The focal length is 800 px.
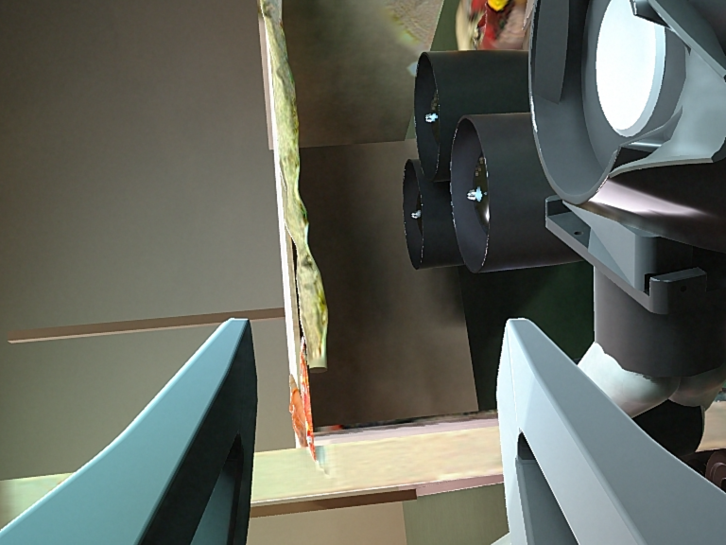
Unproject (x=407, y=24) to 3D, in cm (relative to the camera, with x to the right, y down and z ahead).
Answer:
(5.6, -30.9, 100.0)

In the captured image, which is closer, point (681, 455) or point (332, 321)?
point (681, 455)

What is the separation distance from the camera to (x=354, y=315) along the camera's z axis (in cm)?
123.0

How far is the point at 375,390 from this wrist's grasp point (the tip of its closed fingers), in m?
1.102

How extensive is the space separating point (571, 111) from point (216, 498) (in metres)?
0.185

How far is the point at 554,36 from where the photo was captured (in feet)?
0.780

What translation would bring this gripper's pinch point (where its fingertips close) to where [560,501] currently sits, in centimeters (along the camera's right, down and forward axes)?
(1.8, 1.2, -3.0)

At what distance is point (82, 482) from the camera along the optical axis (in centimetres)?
6.7

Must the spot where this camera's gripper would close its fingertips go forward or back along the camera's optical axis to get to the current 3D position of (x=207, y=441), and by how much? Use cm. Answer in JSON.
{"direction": "back", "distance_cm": 3.0}

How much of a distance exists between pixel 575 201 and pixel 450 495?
1.712 m

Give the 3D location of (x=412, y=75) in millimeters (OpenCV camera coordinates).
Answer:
(69, -275, 1121)

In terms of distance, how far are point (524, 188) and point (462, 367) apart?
2.156 ft

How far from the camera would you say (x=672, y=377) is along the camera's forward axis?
0.339 metres

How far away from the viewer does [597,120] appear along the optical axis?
234 mm

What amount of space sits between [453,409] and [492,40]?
531 millimetres

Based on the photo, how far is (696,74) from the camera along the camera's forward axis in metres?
0.172

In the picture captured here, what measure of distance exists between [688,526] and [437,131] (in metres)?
0.752

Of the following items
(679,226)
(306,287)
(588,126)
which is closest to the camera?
(679,226)

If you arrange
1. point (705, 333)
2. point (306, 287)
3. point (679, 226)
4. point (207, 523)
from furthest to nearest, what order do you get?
point (306, 287)
point (705, 333)
point (679, 226)
point (207, 523)

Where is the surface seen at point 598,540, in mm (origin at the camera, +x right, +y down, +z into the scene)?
(20, 23, 69)

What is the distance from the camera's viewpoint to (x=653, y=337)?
0.324m

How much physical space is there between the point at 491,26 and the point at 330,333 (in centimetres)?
49.6

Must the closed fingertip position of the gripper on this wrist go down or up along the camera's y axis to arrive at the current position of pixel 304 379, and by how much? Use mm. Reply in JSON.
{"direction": "down", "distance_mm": 55}

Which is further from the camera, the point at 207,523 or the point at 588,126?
the point at 588,126

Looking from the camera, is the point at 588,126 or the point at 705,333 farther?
the point at 705,333

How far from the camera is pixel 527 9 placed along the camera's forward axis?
1.020 metres

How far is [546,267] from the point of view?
104.7cm
